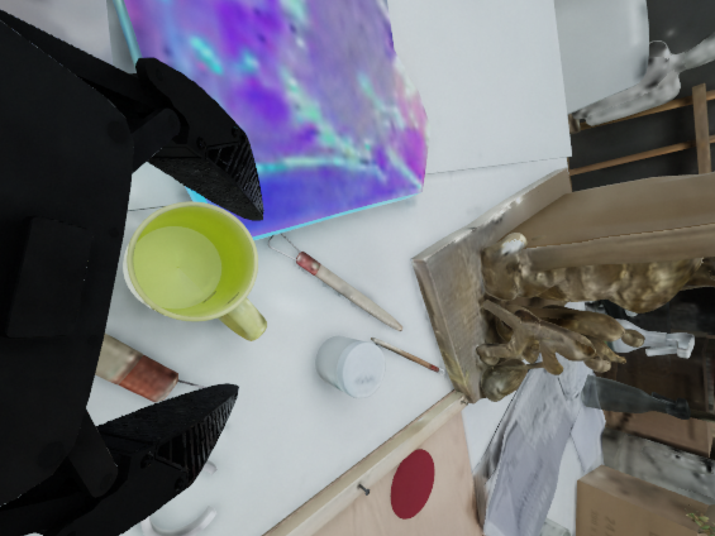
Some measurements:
Looking at this photo, is the grey printed papers at 525,453 or the yellow green cup at 196,282 farther from where the picture was taken?
[a] the grey printed papers [b] the yellow green cup
a
The point at 384,505 vs the point at 475,384: is the first one nearer the camera?
[a] Yes [b] No
a
What's the distance to the point at 87,429 from the camera position?
[a] 4.5 cm [b] 8.0 cm
b
